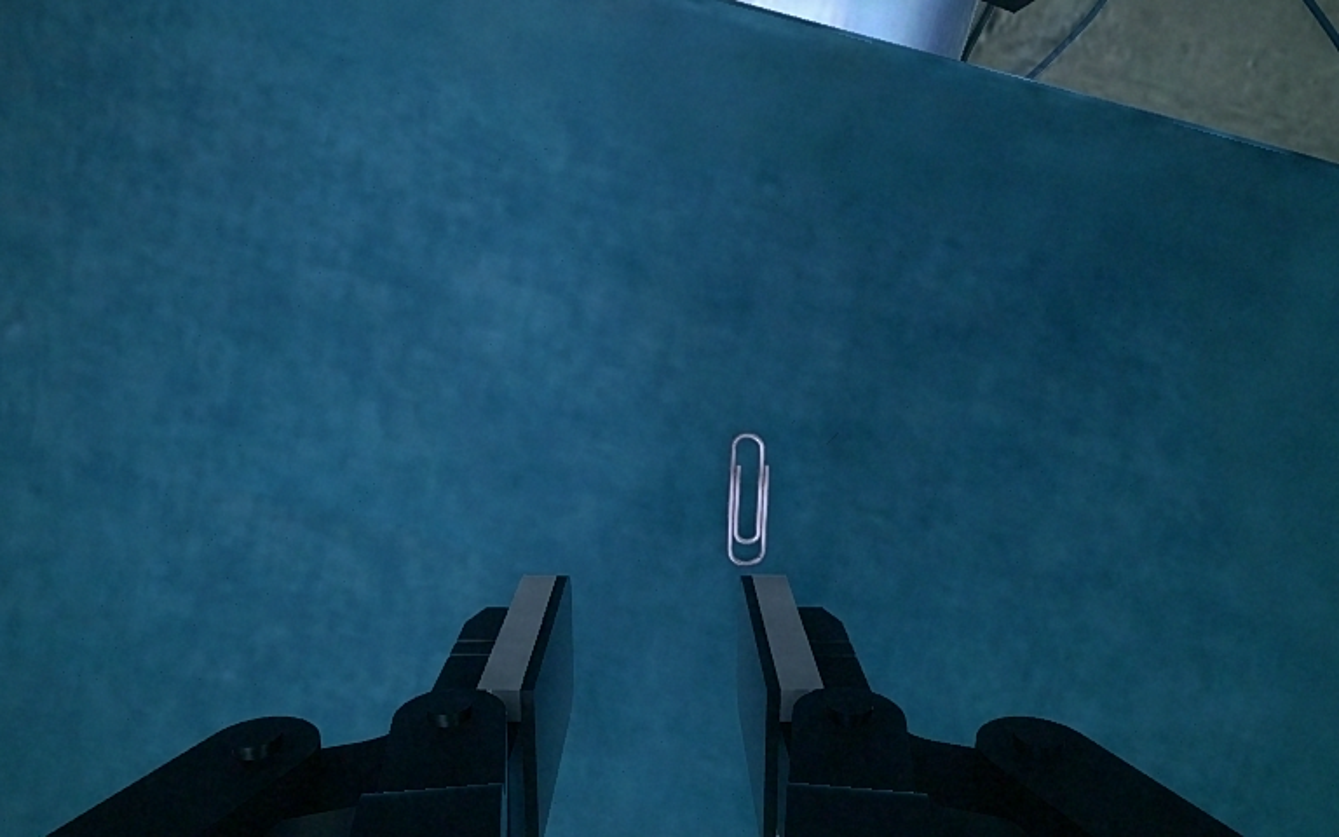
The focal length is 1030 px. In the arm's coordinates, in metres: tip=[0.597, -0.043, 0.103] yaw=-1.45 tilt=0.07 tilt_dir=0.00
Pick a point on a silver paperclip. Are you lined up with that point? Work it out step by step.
Silver paperclip: pixel (761, 504)
Spot straight below the gripper: (656, 529)
Offset right in the picture ≈ 0.022 m
Offset up in the picture ≈ 0.005 m
Picture right, in the arm's axes = (cos(yaw), sin(yaw)) = (cos(-1.45), sin(-1.45)) = (0.121, -0.993)
Picture up, in the arm's axes = (-sin(yaw), cos(yaw)) = (0.993, 0.121)
Move = offset right * picture right + offset up * picture up = 0.022 * (0.121, -0.993) + 0.005 * (0.993, 0.121) = (0.008, -0.021) m
New position = tip + move = (0.597, -0.043) + (0.008, -0.021) = (0.605, -0.064) m
Length of the move = sqrt(0.008^2 + (-0.021)^2) = 0.022 m
Lined up (within 0.02 m)? 0.022 >= 0.02, so no
